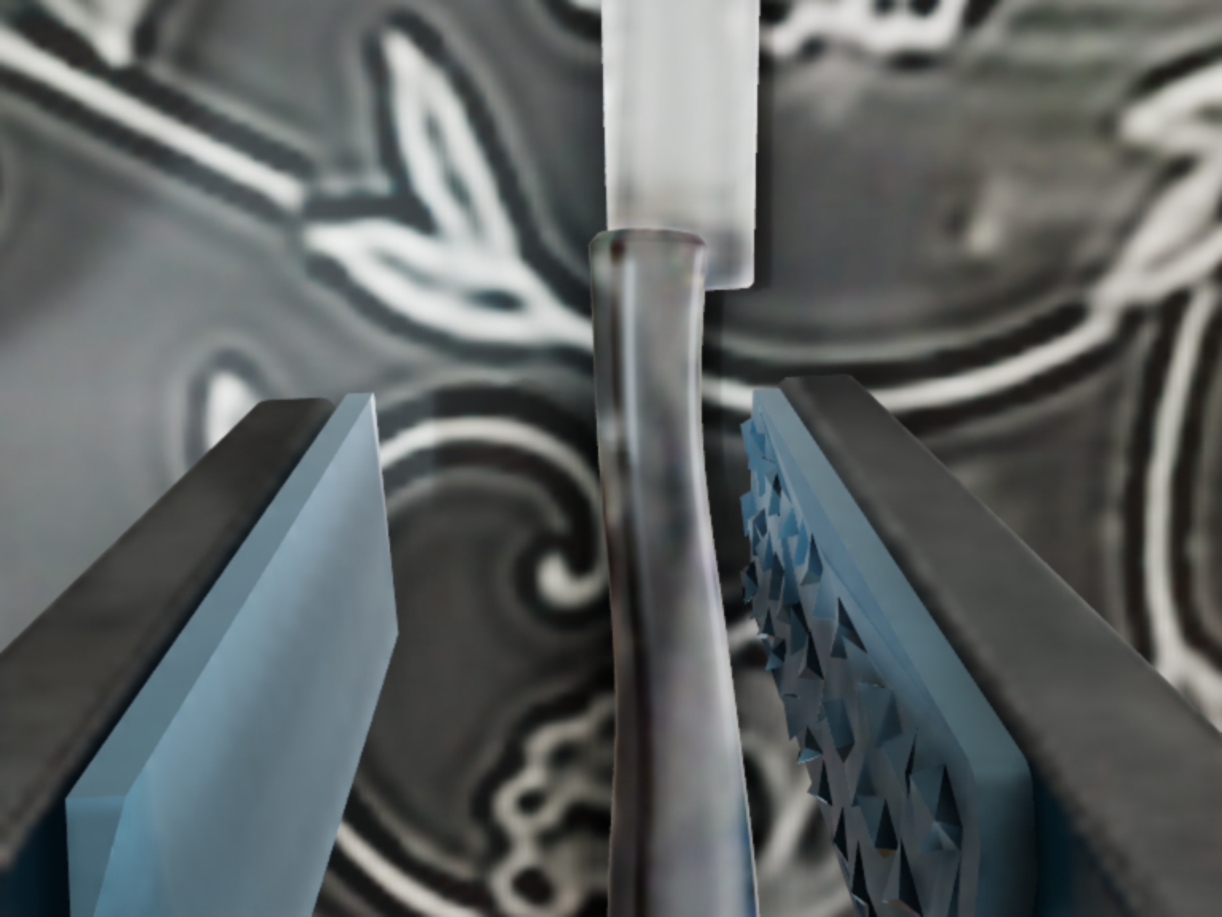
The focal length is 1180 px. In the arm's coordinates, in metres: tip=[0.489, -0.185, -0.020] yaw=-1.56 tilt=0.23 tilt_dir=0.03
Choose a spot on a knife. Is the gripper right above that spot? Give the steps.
Knife: at (646, 258)
Spot straight below the gripper: (569, 476)
Gap right in the picture ≈ 0.008 m
Gap up in the picture ≈ 0.020 m
Picture right, in the arm's axes = (cos(yaw), sin(yaw)) = (cos(-1.56), sin(-1.56)) = (0.011, -1.000)
Picture up, in the arm's axes = (-sin(yaw), cos(yaw)) = (1.000, 0.011)
Move = gap right · picture right + gap up · picture up = 0.008 · (0.011, -1.000) + 0.020 · (1.000, 0.011) = (0.020, -0.008) m
Goal = tip + move = (0.489, -0.185) + (0.020, -0.008) = (0.509, -0.193) m
Distance to move = √(0.020² + (-0.008)²) = 0.022 m
Lined up (within 0.02 m)? 0.022 ≥ 0.02, so no
